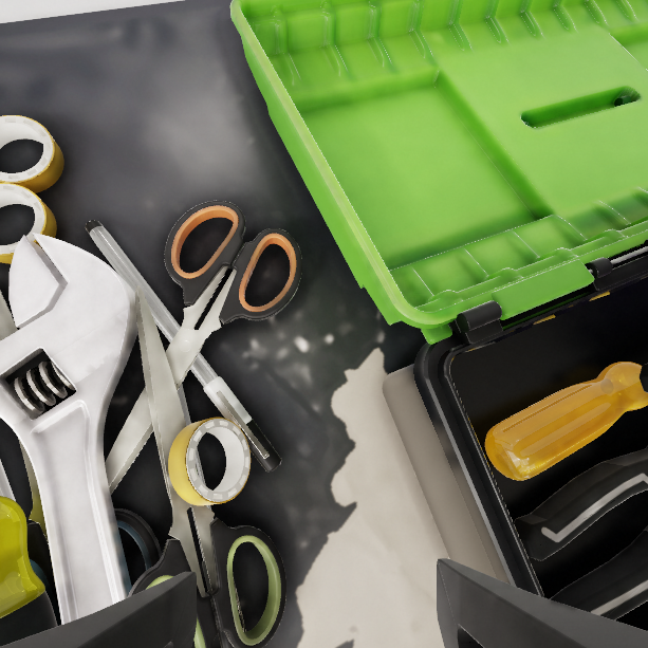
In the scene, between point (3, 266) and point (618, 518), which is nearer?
point (3, 266)

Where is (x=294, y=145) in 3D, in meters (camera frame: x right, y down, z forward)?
(-0.015, -0.088, 0.200)

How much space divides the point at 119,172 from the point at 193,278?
2.93 inches

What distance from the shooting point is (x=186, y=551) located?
0.166m

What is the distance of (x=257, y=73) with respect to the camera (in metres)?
0.215

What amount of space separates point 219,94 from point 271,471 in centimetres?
20.8

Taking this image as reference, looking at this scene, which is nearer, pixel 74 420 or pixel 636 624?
pixel 74 420

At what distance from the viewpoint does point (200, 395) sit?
197mm

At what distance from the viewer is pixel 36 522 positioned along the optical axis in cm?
17.1

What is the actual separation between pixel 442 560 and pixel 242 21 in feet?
0.782

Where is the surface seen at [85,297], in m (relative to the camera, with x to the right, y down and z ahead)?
(-0.101, -0.011, 0.171)

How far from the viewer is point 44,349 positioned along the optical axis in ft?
0.539

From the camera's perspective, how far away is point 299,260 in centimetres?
20.2

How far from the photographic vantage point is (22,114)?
206 millimetres

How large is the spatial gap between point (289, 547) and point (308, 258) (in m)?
0.145

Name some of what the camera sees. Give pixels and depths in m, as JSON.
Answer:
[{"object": "orange handled scissors", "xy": [224, 306], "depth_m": 0.193}, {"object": "green handled scissors", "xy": [214, 613], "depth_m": 0.164}, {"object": "silver adjustable wrench", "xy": [92, 330], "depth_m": 0.169}, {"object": "orange handled screwdriver", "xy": [571, 414], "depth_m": 0.203}, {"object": "small tape roll", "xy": [45, 170], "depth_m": 0.192}]

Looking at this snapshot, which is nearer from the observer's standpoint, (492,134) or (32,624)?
(32,624)

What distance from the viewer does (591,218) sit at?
20.8cm
